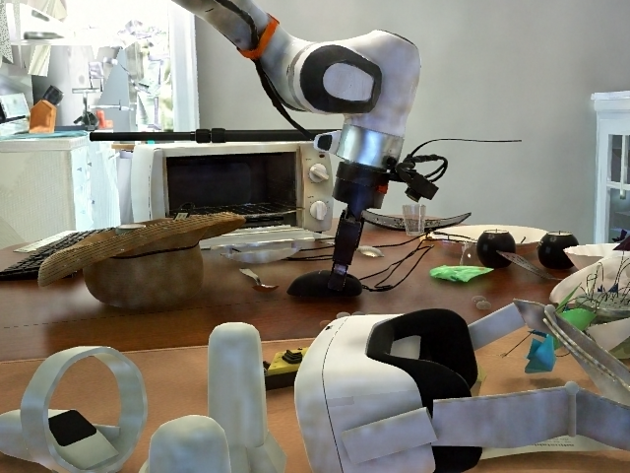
### Tell me whether the black computer mouse at (313, 286) is closer to the camera than the controller at (108, 452). Return JSON.
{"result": false}

### Depth estimate for the spot at pixel (352, 375), please. Measure in millimeters. Return JSON.
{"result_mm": 519}

### Which is nearest the camera out of the vr headset at (353, 417) and the straw hat at (152, 270)? Return JSON.
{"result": "vr headset"}

